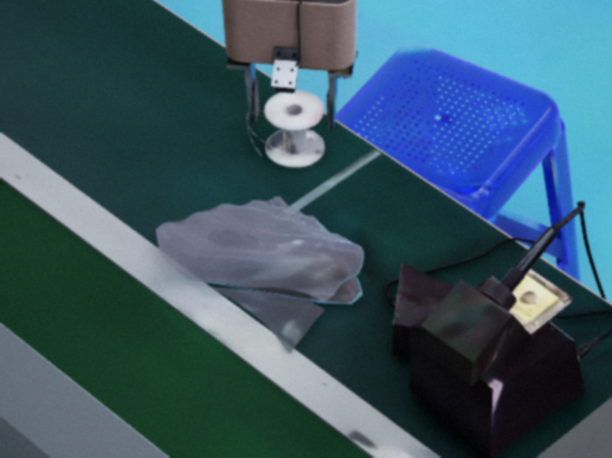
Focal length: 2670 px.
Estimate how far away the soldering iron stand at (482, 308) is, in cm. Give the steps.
Actual size: about 9.4 cm
Edge pixels: (458, 281), (519, 348)
Apparent size = sqrt((519 - 458)^2 + (348 - 281)^2) = 91 px
Depth = focal length * actual size / apparent size = 2670 * 9.4 / 91 = 275.8 cm
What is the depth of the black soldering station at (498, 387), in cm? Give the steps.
Actual size: about 18.6 cm
Edge pixels: (409, 384), (584, 391)
Apparent size = sqrt((584 - 409)^2 + (391 - 384)^2) = 175 px
Depth = focal length * actual size / apparent size = 2670 * 18.6 / 175 = 283.8 cm
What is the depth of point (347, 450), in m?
2.796
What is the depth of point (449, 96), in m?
3.715
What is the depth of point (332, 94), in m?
3.054
